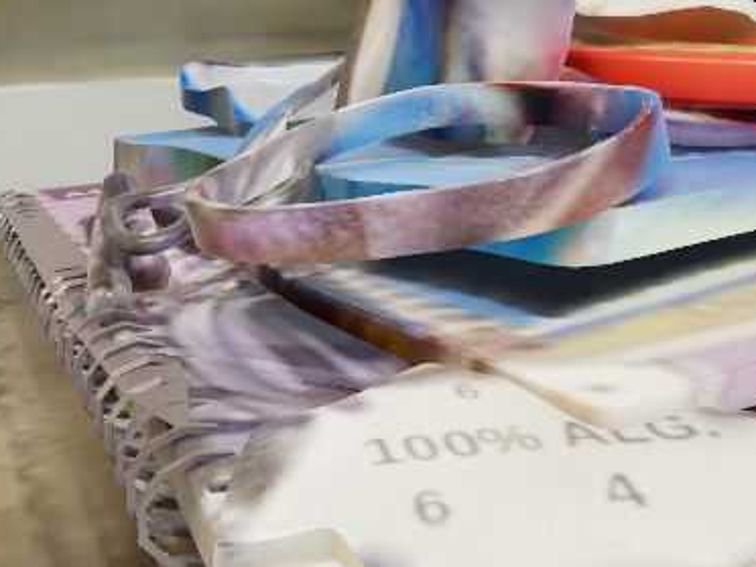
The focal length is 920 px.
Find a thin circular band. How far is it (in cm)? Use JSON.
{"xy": [405, 232], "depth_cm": 12.3}
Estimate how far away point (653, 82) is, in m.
0.176
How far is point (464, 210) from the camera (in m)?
0.121
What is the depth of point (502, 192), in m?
0.121
